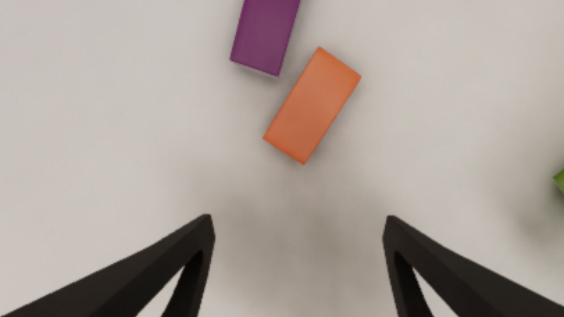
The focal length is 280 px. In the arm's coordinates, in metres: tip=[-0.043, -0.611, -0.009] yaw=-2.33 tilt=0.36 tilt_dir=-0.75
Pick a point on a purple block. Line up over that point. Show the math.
Purple block: pixel (268, 9)
Spot straight below the gripper: (300, 191)
Gap right in the image ≈ -0.018 m
Gap up in the image ≈ 0.100 m
Image right, in the arm's axes = (cos(yaw), sin(yaw)) = (cos(-2.33), sin(-2.33)) = (-0.688, -0.725)
Image up, in the arm's axes = (-sin(yaw), cos(yaw)) = (0.725, -0.688)
Move = gap right · image right + gap up · image up = -0.018 · (-0.688, -0.725) + 0.100 · (0.725, -0.688) = (0.085, -0.056) m
Goal = tip + move = (-0.043, -0.611) + (0.085, -0.056) = (0.042, -0.667) m
Distance to move = √(0.085² + (-0.056)²) = 0.102 m
Already lined up (within 0.02 m)? 0.102 ≥ 0.02, so no
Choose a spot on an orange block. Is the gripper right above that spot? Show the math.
Orange block: pixel (302, 109)
Spot straight below the gripper: (300, 191)
Gap right in the image ≈ 0.001 m
Gap up in the image ≈ 0.050 m
Image right, in the arm's axes = (cos(yaw), sin(yaw)) = (cos(-2.33), sin(-2.33)) = (-0.688, -0.725)
Image up, in the arm's axes = (-sin(yaw), cos(yaw)) = (0.725, -0.688)
Move = gap right · image right + gap up · image up = 0.001 · (-0.688, -0.725) + 0.050 · (0.725, -0.688) = (0.036, -0.035) m
Goal = tip + move = (-0.043, -0.611) + (0.036, -0.035) = (-0.007, -0.646) m
Distance to move = √(0.036² + (-0.035)²) = 0.050 m
Lined up (within 0.02 m)? 0.050 ≥ 0.02, so no
